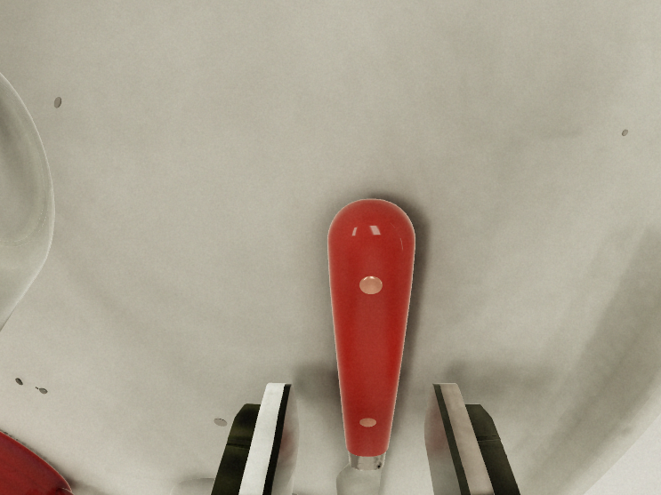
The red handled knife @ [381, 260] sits 7.8 centimeters from the camera.
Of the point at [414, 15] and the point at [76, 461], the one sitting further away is the point at [76, 461].
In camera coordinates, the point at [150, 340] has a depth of 11.0 centimeters.
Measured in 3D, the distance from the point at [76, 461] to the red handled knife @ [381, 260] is 19.8 centimeters.
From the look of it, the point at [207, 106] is 7.5 centimeters from the camera.
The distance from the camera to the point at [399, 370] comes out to 9.9 centimeters.
